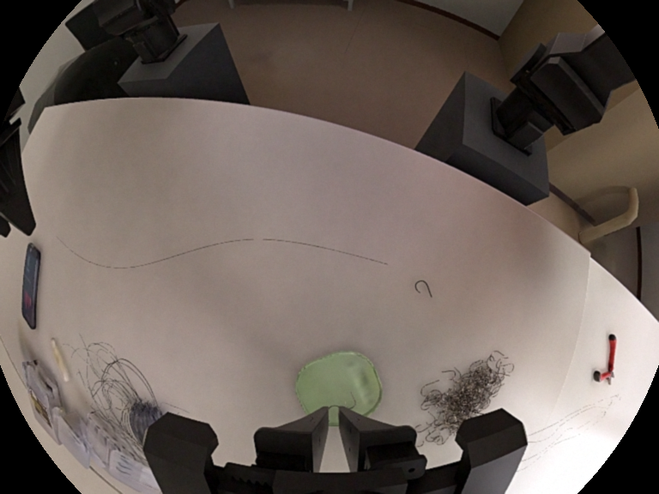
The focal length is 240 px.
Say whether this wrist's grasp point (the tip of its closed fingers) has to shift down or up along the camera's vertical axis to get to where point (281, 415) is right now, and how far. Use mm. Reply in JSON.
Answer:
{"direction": "down", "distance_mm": 19}

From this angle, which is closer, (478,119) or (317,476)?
(317,476)

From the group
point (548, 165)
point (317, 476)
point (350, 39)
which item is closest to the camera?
point (317, 476)

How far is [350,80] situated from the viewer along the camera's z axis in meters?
1.056

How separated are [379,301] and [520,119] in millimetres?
241

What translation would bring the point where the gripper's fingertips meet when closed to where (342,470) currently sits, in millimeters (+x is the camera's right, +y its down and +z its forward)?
(9, 88, 5)

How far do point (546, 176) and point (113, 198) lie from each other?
51.8 cm

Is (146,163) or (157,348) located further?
(146,163)

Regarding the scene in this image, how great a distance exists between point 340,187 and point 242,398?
0.652 feet

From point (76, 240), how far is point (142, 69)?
0.275 m

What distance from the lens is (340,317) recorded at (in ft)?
0.592

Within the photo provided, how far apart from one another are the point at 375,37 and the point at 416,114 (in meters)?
0.714

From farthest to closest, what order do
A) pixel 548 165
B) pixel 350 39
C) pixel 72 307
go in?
1. pixel 350 39
2. pixel 548 165
3. pixel 72 307

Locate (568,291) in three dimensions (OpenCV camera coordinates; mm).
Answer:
(291, 54, 187)

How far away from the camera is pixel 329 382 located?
0.559ft

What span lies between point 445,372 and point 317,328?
121mm

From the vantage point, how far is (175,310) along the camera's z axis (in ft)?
0.582

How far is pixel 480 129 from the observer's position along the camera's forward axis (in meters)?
0.212

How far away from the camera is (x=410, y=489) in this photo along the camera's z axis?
0.212 feet

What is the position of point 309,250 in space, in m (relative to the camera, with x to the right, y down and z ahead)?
(-0.016, 0.002, 0.187)

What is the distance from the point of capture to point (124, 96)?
510 millimetres

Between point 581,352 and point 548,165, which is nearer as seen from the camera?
point 581,352

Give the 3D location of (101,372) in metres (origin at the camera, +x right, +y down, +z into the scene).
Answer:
(-0.265, 0.146, 0.162)

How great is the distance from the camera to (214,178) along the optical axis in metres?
0.194

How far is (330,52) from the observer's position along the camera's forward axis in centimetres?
108.9

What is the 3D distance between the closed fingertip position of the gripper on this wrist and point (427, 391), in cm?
8.4

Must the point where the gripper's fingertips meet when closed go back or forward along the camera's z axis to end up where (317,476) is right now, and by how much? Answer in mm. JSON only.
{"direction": "back", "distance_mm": 93}
